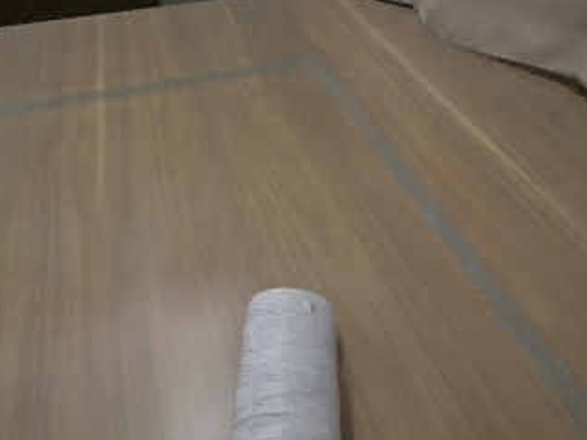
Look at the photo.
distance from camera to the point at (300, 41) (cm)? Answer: 45.4 cm.
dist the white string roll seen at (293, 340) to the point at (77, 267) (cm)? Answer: 17.8 cm.
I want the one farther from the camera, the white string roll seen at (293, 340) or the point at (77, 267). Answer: The point at (77, 267).
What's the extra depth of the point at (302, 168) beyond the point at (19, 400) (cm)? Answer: 12.7 cm.
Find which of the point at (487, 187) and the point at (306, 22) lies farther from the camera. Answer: The point at (306, 22).
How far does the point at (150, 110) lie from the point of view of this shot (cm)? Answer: 35.4 cm.
